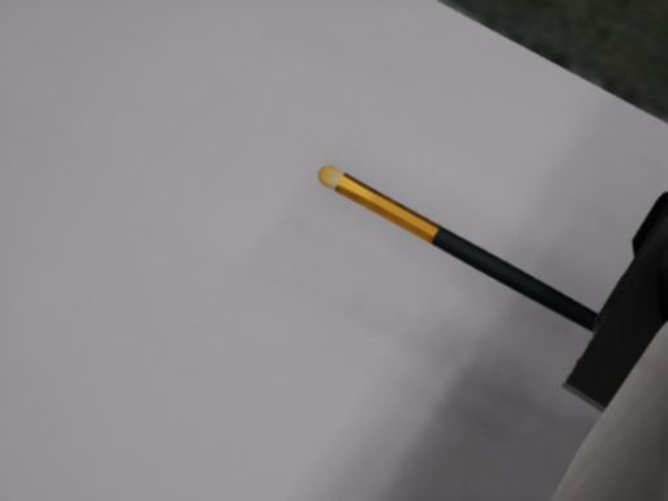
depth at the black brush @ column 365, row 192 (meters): 0.75
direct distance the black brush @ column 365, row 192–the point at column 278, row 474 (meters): 0.10
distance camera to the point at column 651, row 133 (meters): 0.83
